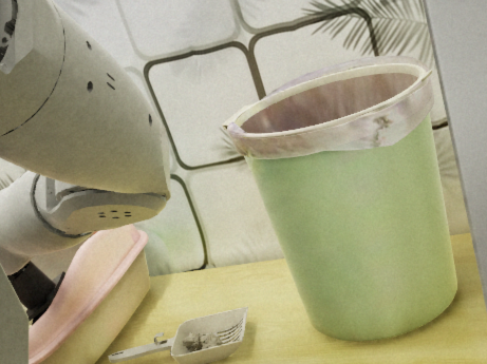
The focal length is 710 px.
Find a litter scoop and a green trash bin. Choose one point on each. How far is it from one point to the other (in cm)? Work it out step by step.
Litter scoop: pixel (212, 323), depth: about 109.3 cm
Green trash bin: pixel (382, 259), depth: about 88.0 cm
Difference in the image plane: about 25.2 cm
Depth difference = 109.3 - 88.0 = 21.3 cm
Total distance = sqrt(difference in the image plane^2 + depth difference^2) = sqrt(25.2^2 + 21.3^2) = 33.0 cm
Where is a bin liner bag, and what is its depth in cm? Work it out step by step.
Location: (404, 116)
Edges: (228, 131), (434, 102)
Apparent size = sqrt((434 - 228)^2 + (131 - 102)^2) = 208 px
Physical size: about 25.3 cm
Distance = focal length * physical size / apparent size = 710 * 25.3 / 208 = 86.4 cm
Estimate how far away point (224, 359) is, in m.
1.02
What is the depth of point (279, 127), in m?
1.02
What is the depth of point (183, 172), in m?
1.26
